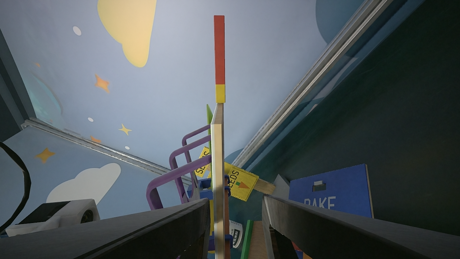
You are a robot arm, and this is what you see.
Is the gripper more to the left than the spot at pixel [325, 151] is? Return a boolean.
true
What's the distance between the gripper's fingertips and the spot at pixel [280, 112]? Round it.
42 cm
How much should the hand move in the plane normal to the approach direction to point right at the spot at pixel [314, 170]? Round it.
right 19 cm, down 7 cm
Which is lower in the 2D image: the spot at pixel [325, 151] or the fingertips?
the fingertips
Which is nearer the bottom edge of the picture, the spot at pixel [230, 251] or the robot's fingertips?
the spot at pixel [230, 251]
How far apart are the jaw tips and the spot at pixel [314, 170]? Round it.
36 cm
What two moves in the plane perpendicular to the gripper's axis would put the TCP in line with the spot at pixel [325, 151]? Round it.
right 21 cm, down 3 cm
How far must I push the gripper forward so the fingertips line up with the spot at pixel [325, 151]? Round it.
29 cm
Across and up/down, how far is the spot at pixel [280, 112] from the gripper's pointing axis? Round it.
right 14 cm, up 6 cm
